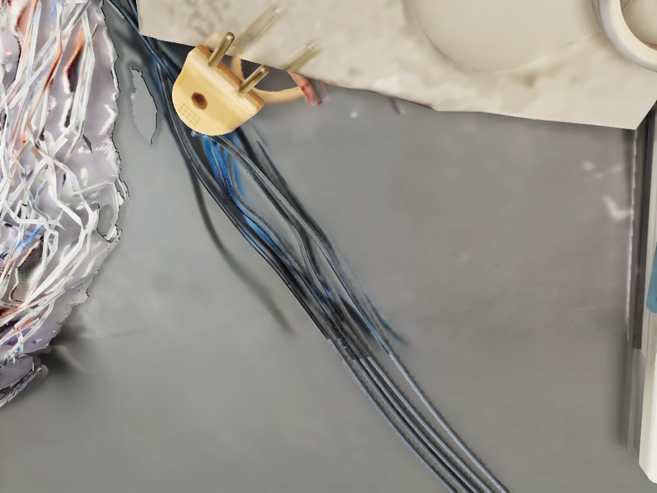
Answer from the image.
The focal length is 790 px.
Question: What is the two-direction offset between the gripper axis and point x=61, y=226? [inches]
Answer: 5 to the left; 4 down

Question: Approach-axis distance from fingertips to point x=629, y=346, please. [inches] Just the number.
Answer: 9

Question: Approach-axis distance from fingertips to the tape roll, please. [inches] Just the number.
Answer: 7

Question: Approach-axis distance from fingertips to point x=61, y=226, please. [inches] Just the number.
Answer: 10

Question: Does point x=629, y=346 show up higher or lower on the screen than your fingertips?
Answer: lower

